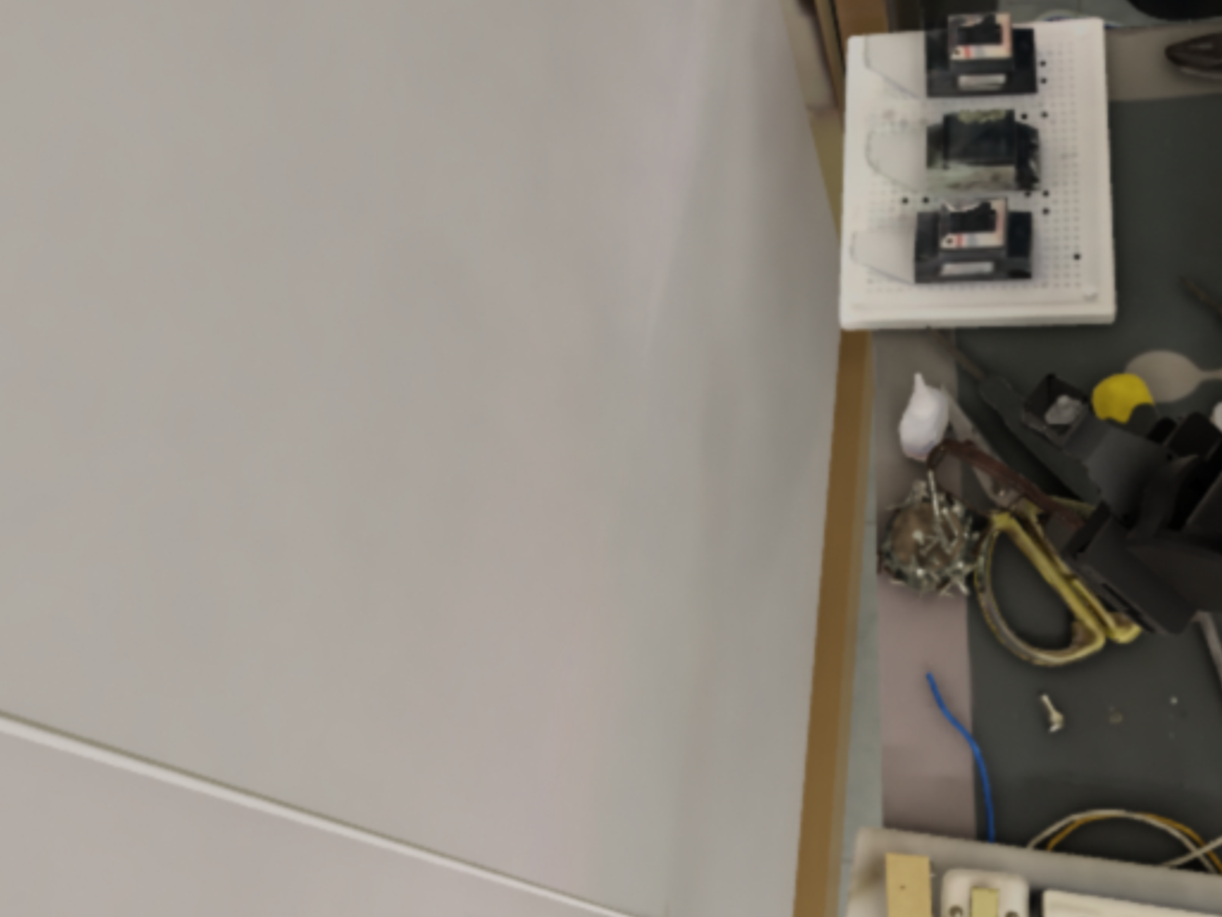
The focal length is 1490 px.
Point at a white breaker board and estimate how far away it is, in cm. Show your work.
Pixel: (1001, 186)
Opposite edges: (976, 14), (976, 326)
Apparent size = 326 - 14 = 312 px
True size: about 21.6 cm
Depth = focal length * true size / apparent size = 1490 * 21.6 / 312 = 103.2 cm
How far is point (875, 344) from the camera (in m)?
1.01
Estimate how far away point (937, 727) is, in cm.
90.4
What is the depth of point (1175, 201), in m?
1.01
